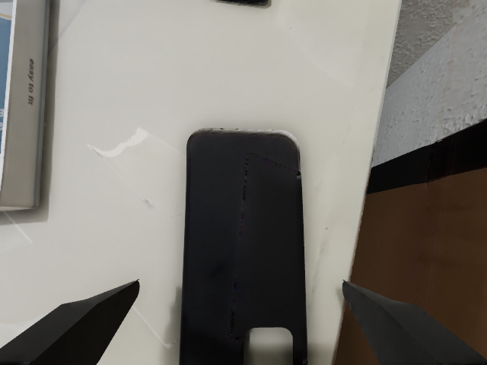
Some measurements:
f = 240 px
(1) In the wrist image, what vertical offset does the black phone case at <228, 190> have from the end effector's pointing axis?
Solution: Go 42 mm up.
(2) Where is the black phone case at <228, 190> left-right relative to the gripper fingers, and how far?
Solution: About 7 mm to the left, I think.
(3) L/R offset to the point at <227, 275> from the tips?
Solution: Best guess: 8 mm to the left.
(4) How much reach is still needed along the approach axis to get level with the point at <446, 252>?
Solution: The point at <446, 252> is 179 mm ahead.
(5) Is the point at <91, 183> beyond where the jaws end up after a 77 mm advance along their pointing direction? Return a boolean.
Solution: false
(6) How far ahead, along the approach direction, is the black phone case at <228, 190> from the gripper fingers?
Solution: I'd say 26 mm.
(7) How far to the side of the end effector does the point at <91, 183> lie?
Solution: Looks like 100 mm to the left.
